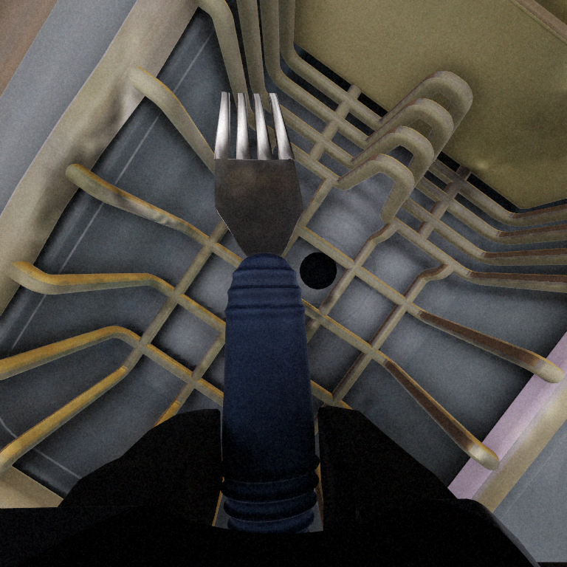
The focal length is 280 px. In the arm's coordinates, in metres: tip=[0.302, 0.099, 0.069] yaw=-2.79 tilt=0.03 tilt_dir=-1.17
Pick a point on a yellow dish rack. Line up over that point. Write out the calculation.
Yellow dish rack: at (500, 112)
Going straight down, the gripper lands at: (275, 378)
Gap right in the picture ≈ 0.065 m
Gap up in the picture ≈ 0.090 m
Picture right, in the arm's axes = (cos(yaw), sin(yaw)) = (cos(-2.79), sin(-2.79)) = (-0.939, -0.344)
Picture up, in the arm's axes = (-sin(yaw), cos(yaw)) = (0.344, -0.939)
Move = gap right · picture right + gap up · picture up = 0.065 · (-0.939, -0.344) + 0.090 · (0.344, -0.939) = (-0.030, -0.107) m
New position = tip + move = (0.302, 0.099) + (-0.030, -0.107) = (0.272, -0.008) m
Length of the move = √((-0.030)² + (-0.107)²) = 0.111 m
Lined up already (within 0.02 m)? 0.111 ≥ 0.02, so no
